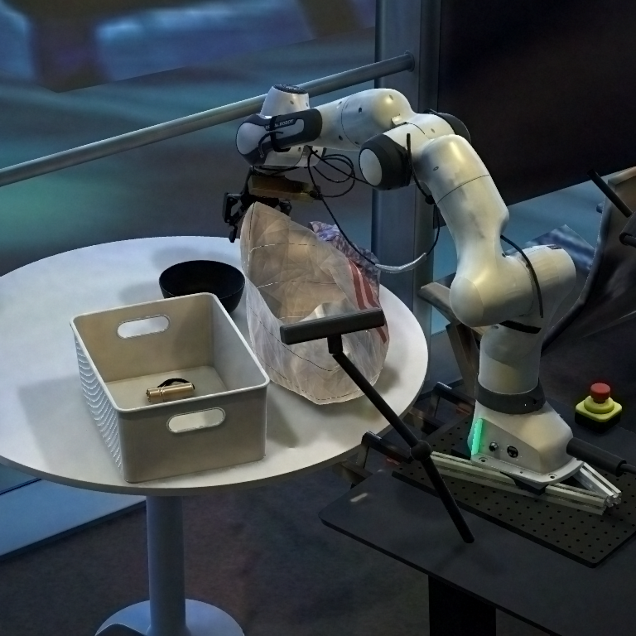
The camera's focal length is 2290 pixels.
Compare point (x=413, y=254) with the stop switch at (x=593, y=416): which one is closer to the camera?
Should be the stop switch at (x=593, y=416).
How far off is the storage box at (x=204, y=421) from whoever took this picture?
Its depth is about 437 cm.
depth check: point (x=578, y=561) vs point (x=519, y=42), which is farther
point (x=519, y=42)
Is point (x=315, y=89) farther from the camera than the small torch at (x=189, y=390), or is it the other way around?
It would be point (x=315, y=89).
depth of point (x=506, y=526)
Depth: 407 cm.
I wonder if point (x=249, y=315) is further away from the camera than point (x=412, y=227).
no
